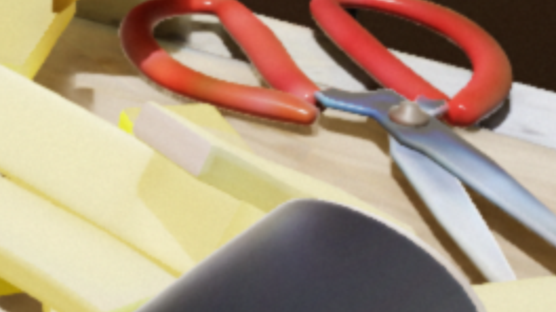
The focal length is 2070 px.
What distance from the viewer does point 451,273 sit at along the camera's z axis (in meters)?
0.25

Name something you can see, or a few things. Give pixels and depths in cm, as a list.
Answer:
- red handled scissors (403, 121): 60.2 cm

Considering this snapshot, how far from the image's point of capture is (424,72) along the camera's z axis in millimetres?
682

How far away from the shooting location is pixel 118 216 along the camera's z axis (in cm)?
50.2

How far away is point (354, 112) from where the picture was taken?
24.07 inches

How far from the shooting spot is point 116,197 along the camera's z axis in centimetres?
50.4

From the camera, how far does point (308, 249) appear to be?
0.27 m

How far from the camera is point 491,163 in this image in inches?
23.06

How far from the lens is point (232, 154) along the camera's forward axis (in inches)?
18.65
